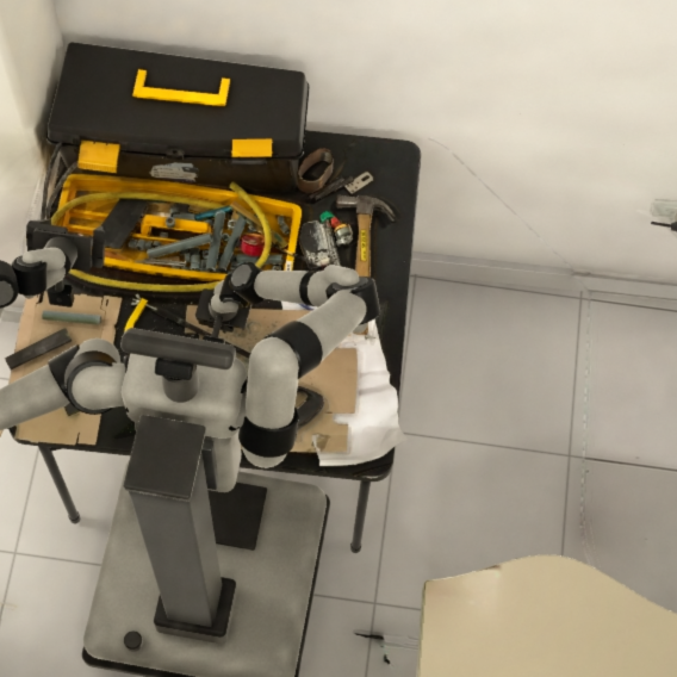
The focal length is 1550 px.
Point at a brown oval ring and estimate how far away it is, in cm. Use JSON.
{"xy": [312, 159], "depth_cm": 332.6}
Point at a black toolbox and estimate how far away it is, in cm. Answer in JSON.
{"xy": [233, 105], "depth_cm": 312.3}
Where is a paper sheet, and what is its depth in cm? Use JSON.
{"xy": [373, 401], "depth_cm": 312.5}
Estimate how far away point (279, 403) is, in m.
2.52
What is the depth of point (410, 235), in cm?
328.7
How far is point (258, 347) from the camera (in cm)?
250.2
